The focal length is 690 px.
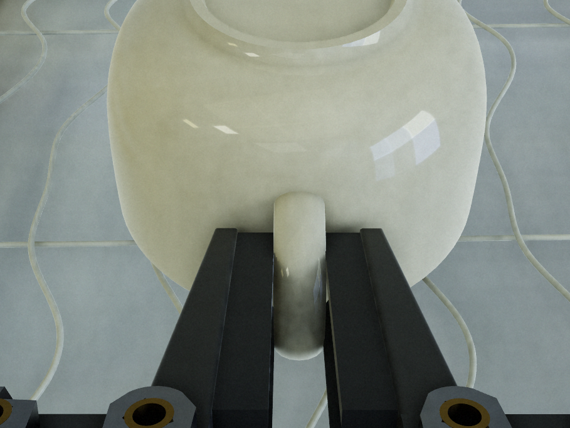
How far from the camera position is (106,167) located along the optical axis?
29.6 centimetres

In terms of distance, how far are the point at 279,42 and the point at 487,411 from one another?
0.273 feet

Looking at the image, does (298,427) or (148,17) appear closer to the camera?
(148,17)

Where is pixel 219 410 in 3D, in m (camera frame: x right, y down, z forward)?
(-0.009, 0.026, 0.093)

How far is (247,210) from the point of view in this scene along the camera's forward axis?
14.1 cm

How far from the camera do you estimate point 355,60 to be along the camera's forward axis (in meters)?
0.139

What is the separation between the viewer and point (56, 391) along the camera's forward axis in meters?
0.229

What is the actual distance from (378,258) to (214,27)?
57mm

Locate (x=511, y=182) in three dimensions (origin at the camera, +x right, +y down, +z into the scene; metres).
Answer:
(0.095, -0.013, 0.289)

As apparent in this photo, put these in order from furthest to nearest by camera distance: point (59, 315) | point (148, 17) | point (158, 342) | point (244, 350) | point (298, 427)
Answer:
point (158, 342) > point (298, 427) > point (59, 315) > point (148, 17) > point (244, 350)

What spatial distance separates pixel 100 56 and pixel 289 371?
0.197 metres

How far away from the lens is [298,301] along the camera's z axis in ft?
0.427

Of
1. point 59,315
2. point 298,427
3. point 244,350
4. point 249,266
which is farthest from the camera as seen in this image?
point 298,427

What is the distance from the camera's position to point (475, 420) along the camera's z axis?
8.5cm

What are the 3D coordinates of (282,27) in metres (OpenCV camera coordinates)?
(-0.001, -0.039, 0.144)

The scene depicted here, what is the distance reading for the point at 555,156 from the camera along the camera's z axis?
0.299 metres

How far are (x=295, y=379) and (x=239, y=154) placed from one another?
118 mm

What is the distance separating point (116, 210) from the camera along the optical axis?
0.919ft

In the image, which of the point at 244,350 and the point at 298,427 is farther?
the point at 298,427

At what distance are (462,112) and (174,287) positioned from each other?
0.143 meters

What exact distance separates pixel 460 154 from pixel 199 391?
0.084m

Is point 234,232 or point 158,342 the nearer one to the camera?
point 234,232

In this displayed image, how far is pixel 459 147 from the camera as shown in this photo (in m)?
0.149
